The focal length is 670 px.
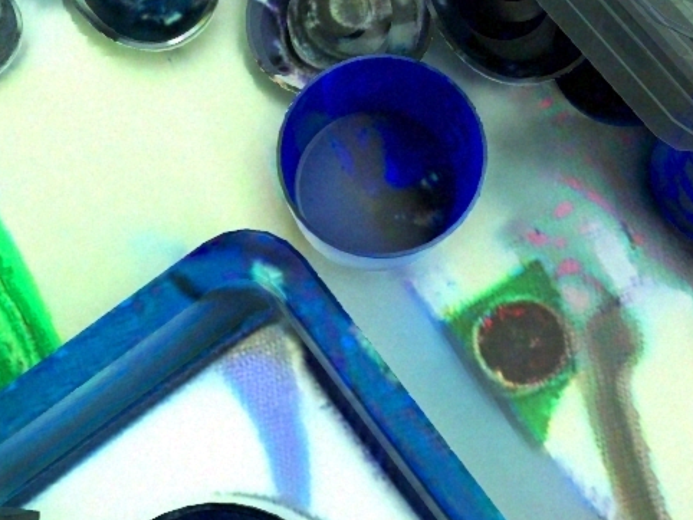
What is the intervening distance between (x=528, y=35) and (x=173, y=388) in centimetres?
19.2

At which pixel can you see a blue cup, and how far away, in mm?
(381, 155), 261 mm

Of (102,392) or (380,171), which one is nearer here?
(102,392)

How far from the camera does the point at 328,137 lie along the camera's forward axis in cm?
26.2

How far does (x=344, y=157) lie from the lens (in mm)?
261

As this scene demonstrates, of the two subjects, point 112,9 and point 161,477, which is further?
point 112,9

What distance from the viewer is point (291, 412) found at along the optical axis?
23.2 centimetres

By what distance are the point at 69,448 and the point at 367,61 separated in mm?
172

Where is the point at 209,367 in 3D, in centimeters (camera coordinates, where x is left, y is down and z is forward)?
(4.8, 3.7, 23.5)

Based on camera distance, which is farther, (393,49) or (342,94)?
(393,49)

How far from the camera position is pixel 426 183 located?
0.851 ft

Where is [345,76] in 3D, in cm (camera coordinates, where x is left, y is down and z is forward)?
(0.0, -6.2, 22.8)

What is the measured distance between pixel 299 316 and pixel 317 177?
0.245ft

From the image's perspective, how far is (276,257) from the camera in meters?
0.207

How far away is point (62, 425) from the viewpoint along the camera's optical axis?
220 millimetres

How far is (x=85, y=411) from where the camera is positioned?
22.3 cm

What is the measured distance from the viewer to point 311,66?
0.266m

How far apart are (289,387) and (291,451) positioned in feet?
0.071
